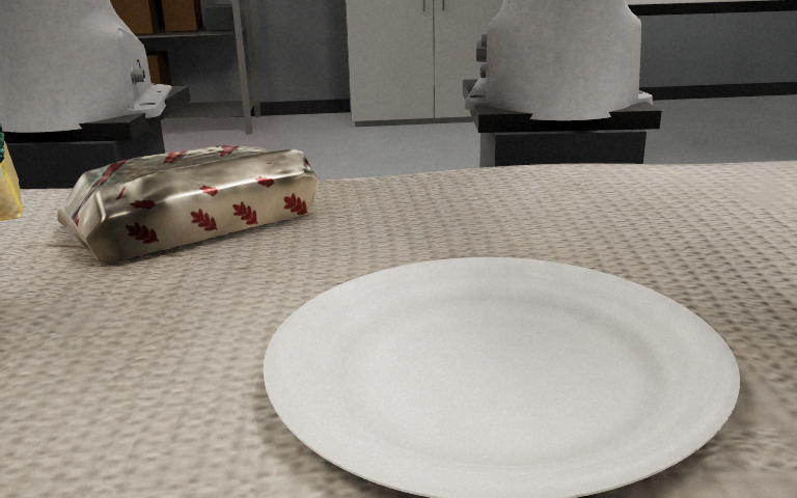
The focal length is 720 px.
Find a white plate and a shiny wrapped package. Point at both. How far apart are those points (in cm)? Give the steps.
White plate: at (416, 393), depth ≈ 27.2 cm
Shiny wrapped package: at (196, 188), depth ≈ 42.1 cm
Gap in the image plane ≈ 15.4 cm
Depth gap = 42.1 - 27.2 = 14.9 cm
Distance = √(gap in the image plane² + depth gap²) = √(15.4² + 14.9²) = 21.4 cm
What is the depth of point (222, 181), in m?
0.43
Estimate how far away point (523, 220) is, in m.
0.45
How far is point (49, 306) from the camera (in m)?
0.35
